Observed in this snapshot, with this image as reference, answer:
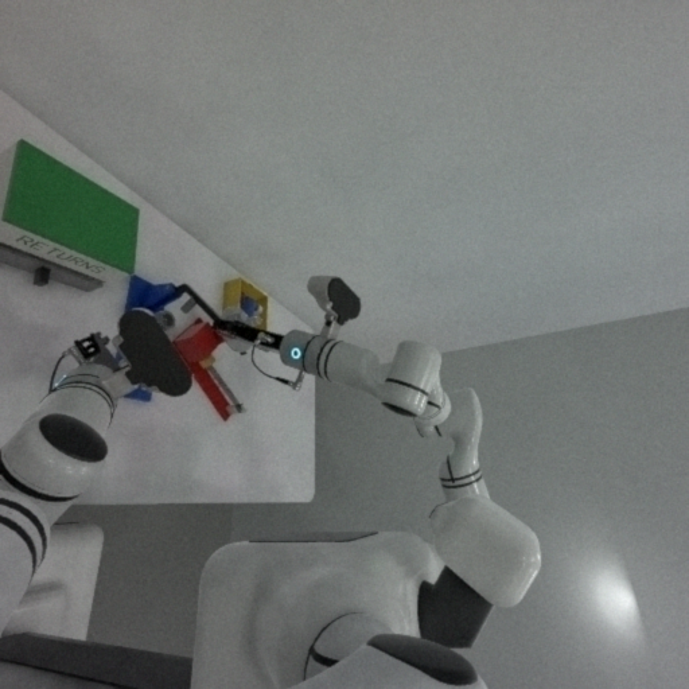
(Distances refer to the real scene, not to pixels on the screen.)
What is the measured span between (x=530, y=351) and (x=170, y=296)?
1.363m

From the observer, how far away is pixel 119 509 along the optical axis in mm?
1357

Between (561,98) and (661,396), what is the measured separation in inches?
45.08

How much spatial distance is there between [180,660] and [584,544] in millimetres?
1246

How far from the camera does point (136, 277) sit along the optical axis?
0.729m

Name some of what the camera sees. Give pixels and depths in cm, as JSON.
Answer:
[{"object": "drawer box", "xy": [84, 230], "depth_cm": 54.2}, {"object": "crusher", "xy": [150, 294], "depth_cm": 72.7}]

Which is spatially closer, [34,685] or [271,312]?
[34,685]

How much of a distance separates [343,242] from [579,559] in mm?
1272

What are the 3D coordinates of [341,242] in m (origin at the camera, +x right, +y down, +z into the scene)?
(-0.009, -0.262, 0.961)

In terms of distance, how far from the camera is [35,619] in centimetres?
80.7

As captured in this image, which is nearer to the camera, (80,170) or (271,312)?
(80,170)

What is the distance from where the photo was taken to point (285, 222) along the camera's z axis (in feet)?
2.910

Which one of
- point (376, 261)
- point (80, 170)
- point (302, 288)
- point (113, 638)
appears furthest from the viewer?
point (113, 638)

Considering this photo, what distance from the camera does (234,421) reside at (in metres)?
0.918

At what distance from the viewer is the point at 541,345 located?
1.513 m

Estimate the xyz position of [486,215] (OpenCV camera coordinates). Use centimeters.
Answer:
(33.7, -30.5, 88.6)

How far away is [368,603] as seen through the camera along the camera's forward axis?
0.322 metres

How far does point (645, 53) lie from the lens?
0.571 metres
